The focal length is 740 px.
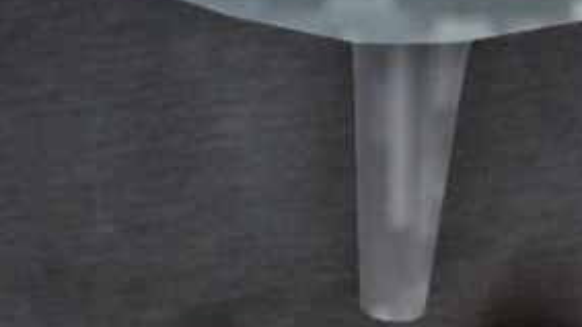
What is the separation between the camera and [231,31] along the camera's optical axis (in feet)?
0.428

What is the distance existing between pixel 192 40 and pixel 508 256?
0.071m

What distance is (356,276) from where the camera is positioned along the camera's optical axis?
0.141m

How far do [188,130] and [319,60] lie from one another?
2.6 centimetres

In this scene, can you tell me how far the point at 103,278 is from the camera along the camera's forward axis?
13.8cm

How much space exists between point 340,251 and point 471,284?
0.026 metres

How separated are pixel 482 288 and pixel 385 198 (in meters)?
0.078

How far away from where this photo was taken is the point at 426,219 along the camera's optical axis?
74 millimetres

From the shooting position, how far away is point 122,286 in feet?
0.455

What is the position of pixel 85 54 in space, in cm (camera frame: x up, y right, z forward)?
(1.9, -3.6, 12.9)

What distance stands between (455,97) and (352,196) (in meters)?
0.067

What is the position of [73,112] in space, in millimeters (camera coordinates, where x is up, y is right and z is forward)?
(9, -39, 131)

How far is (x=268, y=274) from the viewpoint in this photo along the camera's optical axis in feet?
0.460

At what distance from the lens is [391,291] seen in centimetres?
7.6

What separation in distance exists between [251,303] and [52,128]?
0.162ft

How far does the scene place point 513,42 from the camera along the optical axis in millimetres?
134

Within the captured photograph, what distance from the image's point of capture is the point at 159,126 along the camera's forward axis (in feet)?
0.436

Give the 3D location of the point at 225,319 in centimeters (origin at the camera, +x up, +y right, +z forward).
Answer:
(-3.0, -1.3, 14.1)
